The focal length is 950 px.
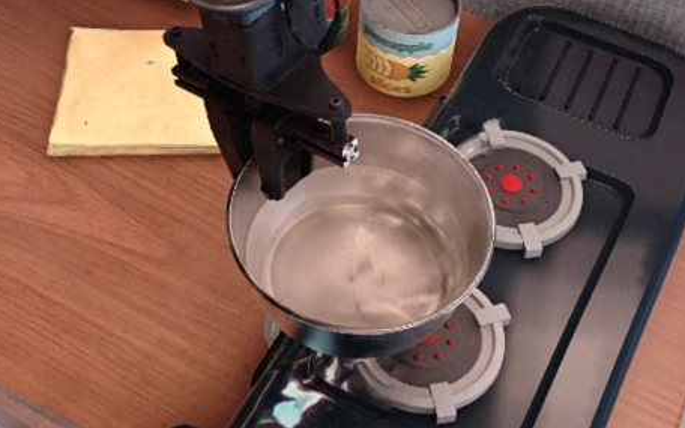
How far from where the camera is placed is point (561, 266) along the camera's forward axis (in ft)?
1.68

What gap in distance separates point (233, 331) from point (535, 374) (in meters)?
0.17

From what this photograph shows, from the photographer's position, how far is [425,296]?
44.8cm

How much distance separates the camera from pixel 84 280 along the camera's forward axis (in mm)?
543

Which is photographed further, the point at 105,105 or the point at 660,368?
the point at 105,105

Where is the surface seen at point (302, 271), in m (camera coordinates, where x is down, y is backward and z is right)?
(0.027, -0.454, -0.019)

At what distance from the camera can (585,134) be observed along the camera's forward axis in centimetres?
56.3

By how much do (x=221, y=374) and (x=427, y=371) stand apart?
115 mm

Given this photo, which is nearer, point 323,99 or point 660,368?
point 323,99

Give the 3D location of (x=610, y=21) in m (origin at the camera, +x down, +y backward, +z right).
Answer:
(-0.132, -0.648, 0.184)

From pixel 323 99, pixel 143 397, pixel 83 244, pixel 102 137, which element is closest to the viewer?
pixel 323 99

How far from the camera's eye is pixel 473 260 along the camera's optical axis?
0.43m

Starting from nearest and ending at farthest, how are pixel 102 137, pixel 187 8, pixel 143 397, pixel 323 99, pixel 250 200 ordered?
1. pixel 323 99
2. pixel 250 200
3. pixel 143 397
4. pixel 102 137
5. pixel 187 8

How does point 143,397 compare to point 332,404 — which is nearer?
point 332,404

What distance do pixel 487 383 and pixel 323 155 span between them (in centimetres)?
14.6

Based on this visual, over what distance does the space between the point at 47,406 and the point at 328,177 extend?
18.7 cm

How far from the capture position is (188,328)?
1.728 ft

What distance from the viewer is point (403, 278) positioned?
1.489 ft

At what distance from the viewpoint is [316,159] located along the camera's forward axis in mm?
462

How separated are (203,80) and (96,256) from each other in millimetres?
171

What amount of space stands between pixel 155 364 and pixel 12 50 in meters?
0.26

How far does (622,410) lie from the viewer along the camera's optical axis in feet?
1.66

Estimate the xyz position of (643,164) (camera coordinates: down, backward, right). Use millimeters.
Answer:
(-29, -551, 176)
